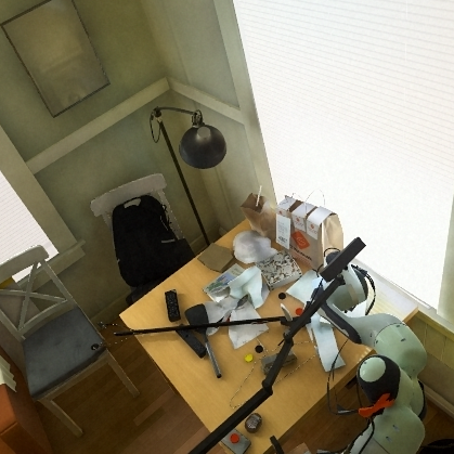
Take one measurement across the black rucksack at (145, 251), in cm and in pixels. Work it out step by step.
Physical span ≈ 45.6 cm
Edge pixels: (125, 202), (157, 280)
Apparent span = √((157 - 125)² + (280 - 202)²) = 84 px
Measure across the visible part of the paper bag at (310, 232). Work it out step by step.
Physical span ≈ 28.6 cm
Edge pixels: (276, 232), (343, 232)
Apparent span = 343 - 276 = 67 px
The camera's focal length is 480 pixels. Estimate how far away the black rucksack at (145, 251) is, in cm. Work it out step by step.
Distance from the camera = focal length · physical span / apparent span = 480 · 45.6 / 84 = 260.6 cm
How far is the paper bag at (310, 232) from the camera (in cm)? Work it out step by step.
Distance from the camera = focal length · physical span / apparent span = 480 · 28.6 / 67 = 204.9 cm
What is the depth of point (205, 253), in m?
2.313
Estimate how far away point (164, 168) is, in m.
2.888
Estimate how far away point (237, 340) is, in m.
1.941
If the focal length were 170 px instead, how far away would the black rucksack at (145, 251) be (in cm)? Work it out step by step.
Distance from the camera = focal length · physical span / apparent span = 170 · 45.6 / 84 = 92.3 cm
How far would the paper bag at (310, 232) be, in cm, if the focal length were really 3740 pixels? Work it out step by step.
Distance from the camera = focal length · physical span / apparent span = 3740 · 28.6 / 67 = 1596.5 cm
